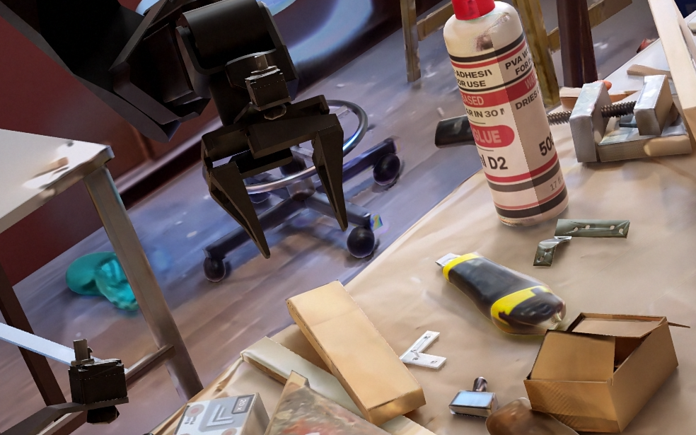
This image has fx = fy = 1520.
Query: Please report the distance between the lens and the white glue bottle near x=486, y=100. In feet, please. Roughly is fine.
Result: Its depth is about 4ft.
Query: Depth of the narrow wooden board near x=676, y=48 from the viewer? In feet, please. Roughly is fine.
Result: About 4ft from the camera.
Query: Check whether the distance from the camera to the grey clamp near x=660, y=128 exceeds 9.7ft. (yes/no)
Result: no
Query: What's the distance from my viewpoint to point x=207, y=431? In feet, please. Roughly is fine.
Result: 4ft.
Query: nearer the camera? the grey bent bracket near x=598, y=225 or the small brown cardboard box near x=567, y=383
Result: That would be the small brown cardboard box.
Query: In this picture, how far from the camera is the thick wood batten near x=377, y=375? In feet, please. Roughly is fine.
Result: About 4ft from the camera.
